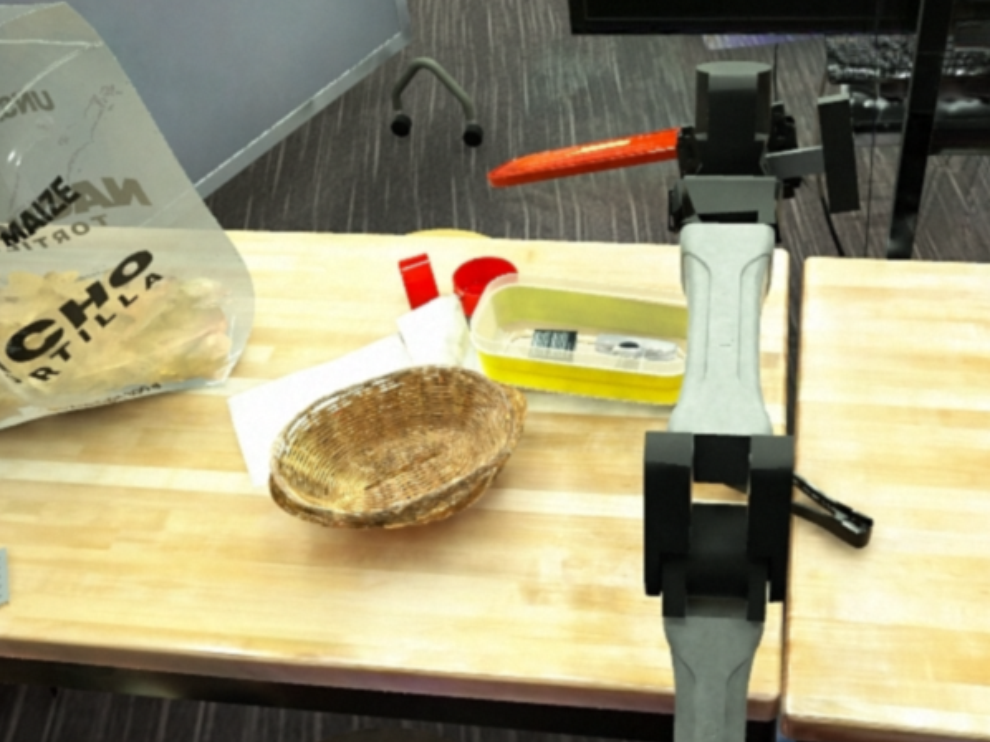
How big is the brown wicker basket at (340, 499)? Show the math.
Actual size ≈ 22.7 cm
Opposite edges: (278, 486), (513, 402)
Size in the image = √((513 - 278)² + (486 - 402)²) = 250 px
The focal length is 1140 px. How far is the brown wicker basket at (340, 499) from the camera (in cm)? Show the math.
Distance from the camera = focal length · actual size / size in the image = 1140 · 22.7 / 250 = 103.5 cm
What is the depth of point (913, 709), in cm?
91.6
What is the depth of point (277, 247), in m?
1.386
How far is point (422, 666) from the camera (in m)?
0.972
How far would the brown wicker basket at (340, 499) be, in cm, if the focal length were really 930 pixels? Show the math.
Distance from the camera = focal length · actual size / size in the image = 930 · 22.7 / 250 = 84.4 cm
